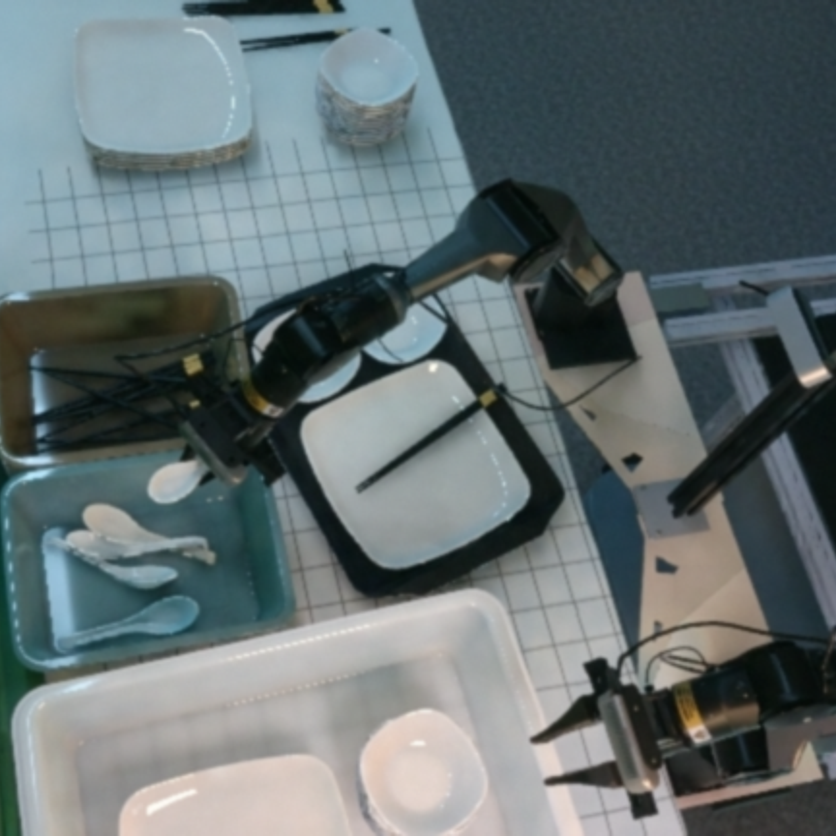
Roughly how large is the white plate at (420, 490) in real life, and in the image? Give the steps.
Physical size ≈ 23.9 cm
Edge pixels: (373, 381), (456, 547)
Size in the image = √((456 − 373)² + (547 − 381)²) = 186 px
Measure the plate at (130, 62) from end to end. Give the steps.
Physical size ≈ 23.9 cm
Edge pixels: (73, 88), (247, 83)
Size in the image = √((247 − 73)² + (88 − 83)²) = 174 px
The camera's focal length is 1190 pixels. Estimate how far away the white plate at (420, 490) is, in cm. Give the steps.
Depth = focal length × physical size ÷ size in the image = 1190 × 23.9 ÷ 186 = 152.9 cm
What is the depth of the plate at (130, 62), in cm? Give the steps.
Depth = focal length × physical size ÷ size in the image = 1190 × 23.9 ÷ 174 = 163.5 cm
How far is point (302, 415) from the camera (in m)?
1.507
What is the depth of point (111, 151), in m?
1.593
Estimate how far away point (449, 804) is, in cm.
126.3
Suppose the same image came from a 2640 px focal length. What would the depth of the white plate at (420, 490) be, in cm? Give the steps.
Depth = focal length × physical size ÷ size in the image = 2640 × 23.9 ÷ 186 = 339.2 cm
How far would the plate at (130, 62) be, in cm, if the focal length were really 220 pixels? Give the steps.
Depth = focal length × physical size ÷ size in the image = 220 × 23.9 ÷ 174 = 30.2 cm
